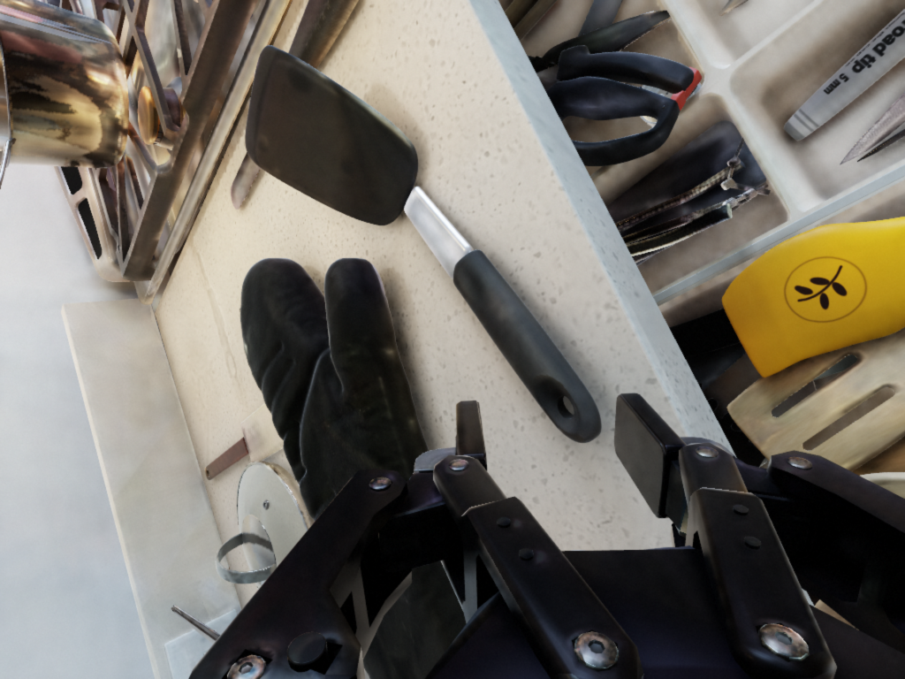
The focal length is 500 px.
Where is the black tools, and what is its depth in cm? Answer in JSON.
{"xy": [601, 93], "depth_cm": 32.2}
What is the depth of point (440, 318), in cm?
31.8
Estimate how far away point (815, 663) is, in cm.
6.4
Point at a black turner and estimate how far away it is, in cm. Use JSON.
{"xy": [376, 164], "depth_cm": 31.3}
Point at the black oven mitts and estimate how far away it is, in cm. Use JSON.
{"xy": [348, 365], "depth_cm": 32.0}
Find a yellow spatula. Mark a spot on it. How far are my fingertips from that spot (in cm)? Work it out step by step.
Where the fingertips would meet: at (544, 422), depth ≈ 16.9 cm
Yellow spatula: at (804, 272), depth ≈ 26.4 cm
Forward = object depth - fingertip depth = 26.4 - 16.9 = 9.5 cm
Right of the fingertips ≈ 15.5 cm
Down from the fingertips ≈ -6.3 cm
Distance = sqrt(forward^2 + right^2 + down^2) = sqrt(9.5^2 + 15.5^2 + (-6.3)^2) = 19.2 cm
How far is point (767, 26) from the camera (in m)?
0.31
